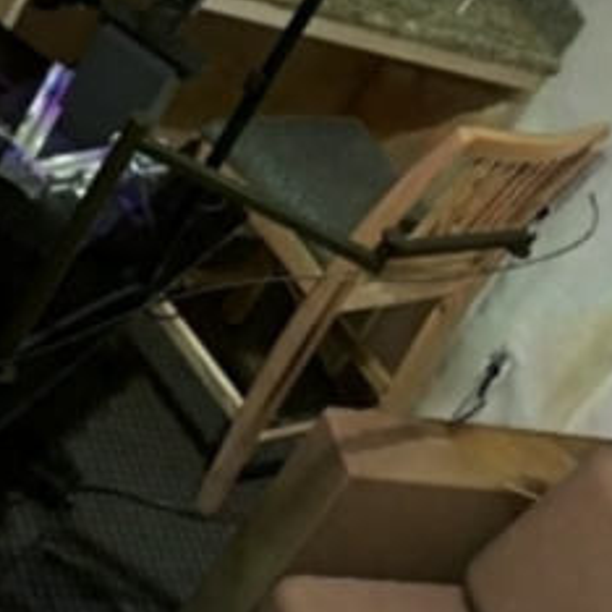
Prompt: Pick the farther one: the surface at 103,189 or the surface at 270,257.
Response: the surface at 270,257

Prompt: Depth reading at the surface at 372,391, in centimetres?
Response: 477 centimetres

Prompt: Say the depth of the surface at 312,299. Use centimetres.
Response: 406 centimetres

Prompt: Is the gap between the camera and the surface at 417,456 smaller than 500 centimetres?
Response: yes

Prompt: Could you work out the distance between the surface at 417,600 and the surface at 417,456, in centimetres?
Response: 27 centimetres

Prompt: Report the depth value at the surface at 155,79. Use centimetres.
Response: 355 centimetres

